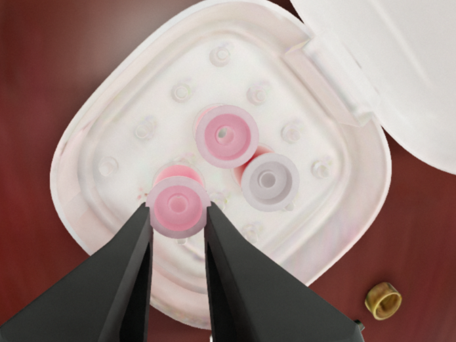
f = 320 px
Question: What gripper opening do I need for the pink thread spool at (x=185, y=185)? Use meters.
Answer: Looks like 0.020 meters.

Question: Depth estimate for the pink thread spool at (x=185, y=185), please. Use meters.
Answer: 0.106 meters or so.

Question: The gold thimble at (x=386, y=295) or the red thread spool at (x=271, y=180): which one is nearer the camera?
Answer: The nearer one is the red thread spool.

